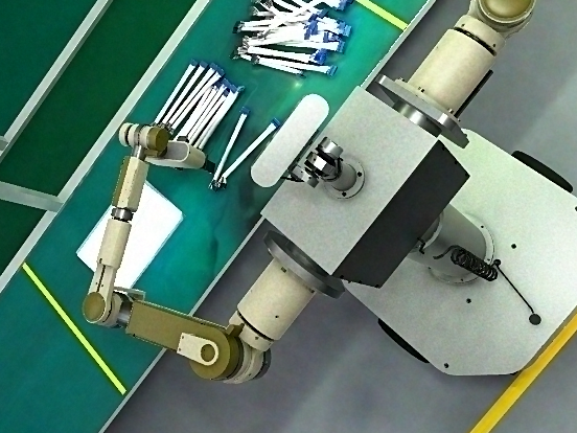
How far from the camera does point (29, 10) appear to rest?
2.306 meters

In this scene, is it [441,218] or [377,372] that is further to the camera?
[377,372]

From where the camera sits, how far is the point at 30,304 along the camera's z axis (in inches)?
82.48

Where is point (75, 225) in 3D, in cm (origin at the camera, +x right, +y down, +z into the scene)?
(-64.1, 2.9, 207.5)

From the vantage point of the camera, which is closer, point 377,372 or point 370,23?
point 370,23

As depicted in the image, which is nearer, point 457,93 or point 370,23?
point 457,93

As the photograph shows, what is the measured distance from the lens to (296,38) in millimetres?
1827

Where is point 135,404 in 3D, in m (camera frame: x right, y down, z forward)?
(-0.597, 0.727, 2.753)

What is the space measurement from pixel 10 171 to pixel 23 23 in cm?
52.6

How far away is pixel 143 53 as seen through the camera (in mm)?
2087

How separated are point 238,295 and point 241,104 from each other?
95.4cm

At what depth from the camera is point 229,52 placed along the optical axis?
195.5 centimetres

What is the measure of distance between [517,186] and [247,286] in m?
1.068

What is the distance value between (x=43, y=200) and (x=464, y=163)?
1.216 metres

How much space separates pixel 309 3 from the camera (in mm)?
1833

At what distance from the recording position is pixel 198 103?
197.1 cm

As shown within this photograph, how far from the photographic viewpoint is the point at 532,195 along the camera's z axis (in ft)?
6.449
